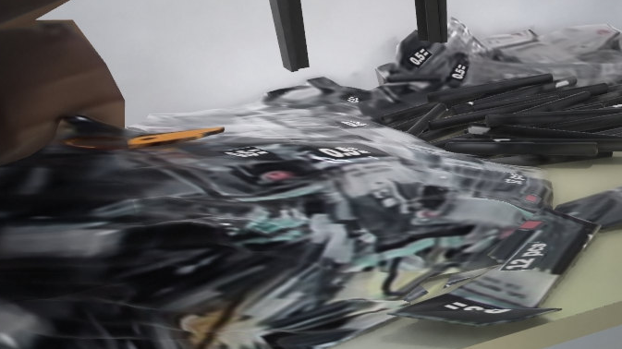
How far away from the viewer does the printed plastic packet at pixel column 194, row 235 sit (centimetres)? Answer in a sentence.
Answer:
The estimated depth of the printed plastic packet at pixel column 194, row 235 from the camera is 62.2 centimeters.
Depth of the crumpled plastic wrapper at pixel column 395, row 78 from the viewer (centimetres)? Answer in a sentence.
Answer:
The distance from the camera to the crumpled plastic wrapper at pixel column 395, row 78 is 103.9 centimeters.
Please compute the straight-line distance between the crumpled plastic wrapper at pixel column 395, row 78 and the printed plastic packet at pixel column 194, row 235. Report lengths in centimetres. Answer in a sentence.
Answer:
As the crow flies, the crumpled plastic wrapper at pixel column 395, row 78 to the printed plastic packet at pixel column 194, row 235 is 48.1 centimeters.
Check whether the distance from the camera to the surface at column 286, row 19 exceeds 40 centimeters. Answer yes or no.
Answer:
yes
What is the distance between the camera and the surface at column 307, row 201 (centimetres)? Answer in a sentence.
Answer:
In camera coordinates, the surface at column 307, row 201 has a depth of 69.2 centimeters.
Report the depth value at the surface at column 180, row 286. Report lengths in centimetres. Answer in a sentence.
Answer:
In camera coordinates, the surface at column 180, row 286 has a depth of 59.1 centimeters.
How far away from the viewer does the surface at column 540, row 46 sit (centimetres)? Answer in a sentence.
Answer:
Relative to the camera, the surface at column 540, row 46 sits at a depth of 109.1 centimeters.
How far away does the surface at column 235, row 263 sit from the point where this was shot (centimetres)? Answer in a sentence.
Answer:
The surface at column 235, row 263 appears at a camera distance of 60.4 centimeters.
